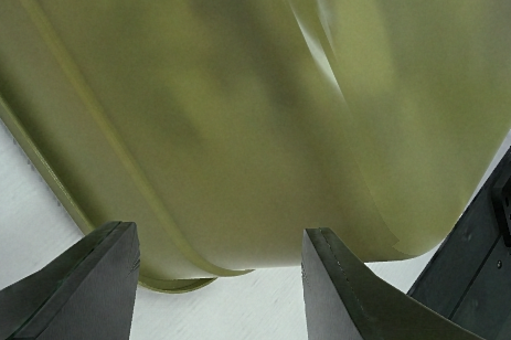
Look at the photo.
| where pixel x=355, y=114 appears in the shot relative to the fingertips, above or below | above |
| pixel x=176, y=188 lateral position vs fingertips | left 2 centimeters |
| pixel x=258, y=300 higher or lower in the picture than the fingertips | lower |
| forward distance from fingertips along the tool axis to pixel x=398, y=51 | 11 centimeters |
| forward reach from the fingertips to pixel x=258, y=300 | 12 centimeters |
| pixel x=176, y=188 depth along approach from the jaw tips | 9 centimeters |
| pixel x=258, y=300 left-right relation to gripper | right |
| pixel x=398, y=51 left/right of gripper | right |
